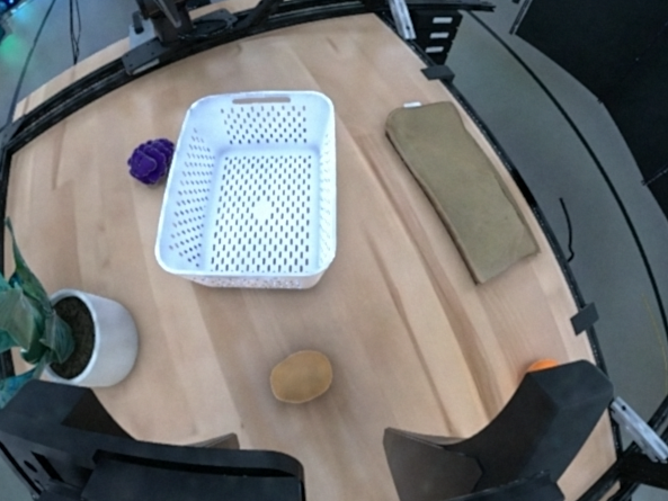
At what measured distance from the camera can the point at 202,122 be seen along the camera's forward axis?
31.7 centimetres

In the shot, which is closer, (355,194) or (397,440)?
(397,440)

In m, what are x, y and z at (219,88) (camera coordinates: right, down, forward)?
(-0.161, -0.239, 0.413)

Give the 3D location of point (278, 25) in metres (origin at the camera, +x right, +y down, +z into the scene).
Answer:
(-0.085, -0.390, 0.464)

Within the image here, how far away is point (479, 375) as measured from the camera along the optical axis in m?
0.306

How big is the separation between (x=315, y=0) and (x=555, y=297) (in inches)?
24.37

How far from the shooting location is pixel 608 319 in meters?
1.222

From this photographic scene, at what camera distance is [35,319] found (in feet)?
0.543

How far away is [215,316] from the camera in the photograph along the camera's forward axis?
30.9cm

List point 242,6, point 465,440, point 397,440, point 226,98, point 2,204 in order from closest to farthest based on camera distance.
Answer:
point 465,440, point 397,440, point 226,98, point 2,204, point 242,6

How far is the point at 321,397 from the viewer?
0.290m

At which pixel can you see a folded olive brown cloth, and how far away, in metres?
(450, 172), 0.375 metres

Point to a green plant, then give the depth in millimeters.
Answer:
(100, 352), 225 millimeters

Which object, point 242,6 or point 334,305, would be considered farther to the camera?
point 242,6

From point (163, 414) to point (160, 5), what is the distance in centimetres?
35.0

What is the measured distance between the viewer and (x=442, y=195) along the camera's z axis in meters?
0.360

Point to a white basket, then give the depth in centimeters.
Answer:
(323, 216), 31.5 centimeters

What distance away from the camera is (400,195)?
0.368m

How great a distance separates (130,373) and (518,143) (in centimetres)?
186.6

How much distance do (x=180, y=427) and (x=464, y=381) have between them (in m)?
0.298
